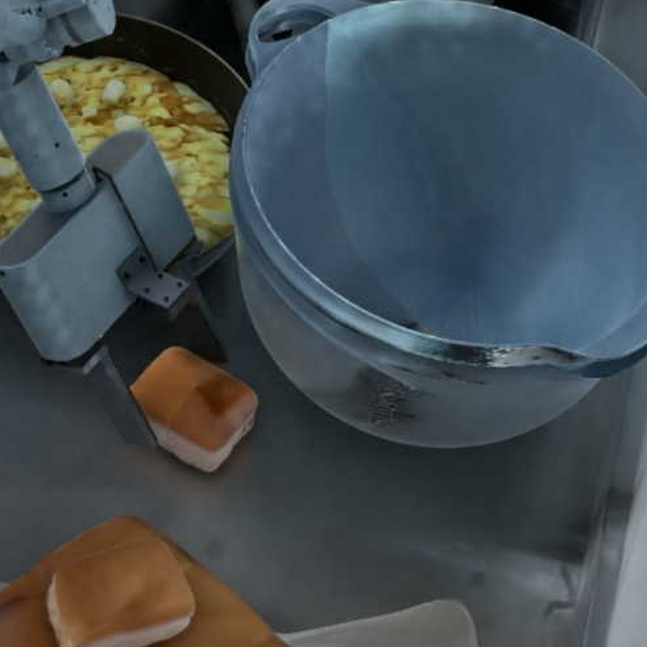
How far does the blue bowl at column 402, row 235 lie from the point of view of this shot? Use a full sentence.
The image puts the blue bowl at column 402, row 235 at a depth of 1.73 metres.
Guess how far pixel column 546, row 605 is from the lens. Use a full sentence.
From where the picture was taken, pixel column 546, row 605 is about 1.58 metres away.
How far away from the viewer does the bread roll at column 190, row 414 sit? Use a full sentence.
From where the picture was taken, the bread roll at column 190, row 414 is about 1.57 metres away.
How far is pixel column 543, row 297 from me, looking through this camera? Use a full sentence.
Pixel column 543, row 297 appears at a camera distance of 1.69 metres.
